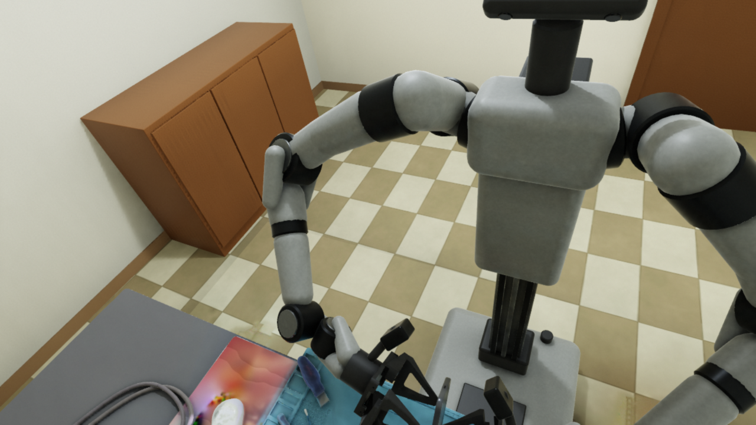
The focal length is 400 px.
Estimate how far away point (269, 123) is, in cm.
223.8
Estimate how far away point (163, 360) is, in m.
0.917
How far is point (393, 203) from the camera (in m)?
2.279
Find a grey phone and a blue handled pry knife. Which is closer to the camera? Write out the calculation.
Grey phone: at (439, 408), depth ≈ 54.9 cm
Blue handled pry knife: at (316, 385), depth ≈ 80.0 cm
Compare the depths: 54.9 < 80.0
Answer: grey phone
